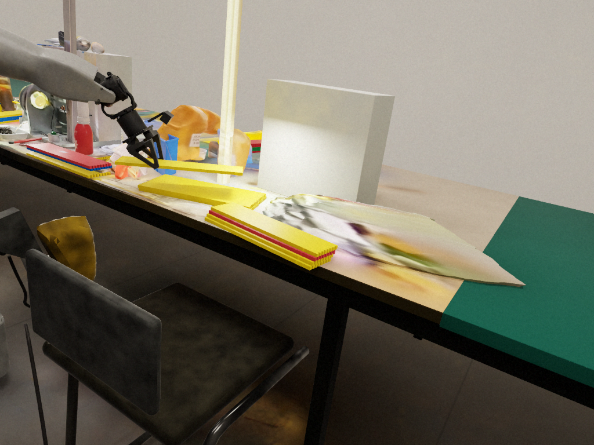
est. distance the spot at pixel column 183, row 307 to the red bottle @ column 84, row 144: 73cm.
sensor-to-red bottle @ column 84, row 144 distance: 150cm.
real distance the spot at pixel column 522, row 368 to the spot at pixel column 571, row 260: 53cm.
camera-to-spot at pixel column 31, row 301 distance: 86cm.
